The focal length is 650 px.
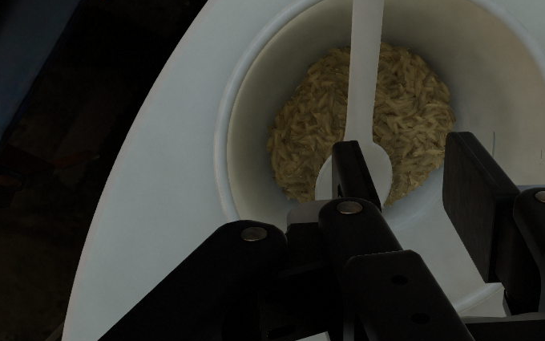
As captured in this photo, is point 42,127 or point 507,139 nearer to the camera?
point 507,139

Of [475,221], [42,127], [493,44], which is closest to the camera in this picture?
[475,221]

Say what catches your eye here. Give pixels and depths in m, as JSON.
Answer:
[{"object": "white spoon", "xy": [358, 121], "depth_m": 0.242}]

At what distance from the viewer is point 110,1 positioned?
4.300 ft

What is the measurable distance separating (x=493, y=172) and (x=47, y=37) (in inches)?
15.33

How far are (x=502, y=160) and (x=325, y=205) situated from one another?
162 mm

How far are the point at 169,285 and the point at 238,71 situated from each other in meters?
0.116

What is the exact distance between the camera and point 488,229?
13.6cm

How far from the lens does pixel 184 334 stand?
0.310 ft

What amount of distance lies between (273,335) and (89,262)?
20.1 centimetres

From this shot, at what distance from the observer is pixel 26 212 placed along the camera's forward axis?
4.458ft

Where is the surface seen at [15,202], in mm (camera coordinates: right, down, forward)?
(-532, 66, 1356)

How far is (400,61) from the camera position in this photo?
11.02 inches

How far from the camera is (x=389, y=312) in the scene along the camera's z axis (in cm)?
8.8

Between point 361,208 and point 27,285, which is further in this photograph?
point 27,285

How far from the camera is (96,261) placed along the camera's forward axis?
302 millimetres

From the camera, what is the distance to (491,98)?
26.6 centimetres

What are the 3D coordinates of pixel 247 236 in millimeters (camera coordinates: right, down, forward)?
(-4, 12, 117)
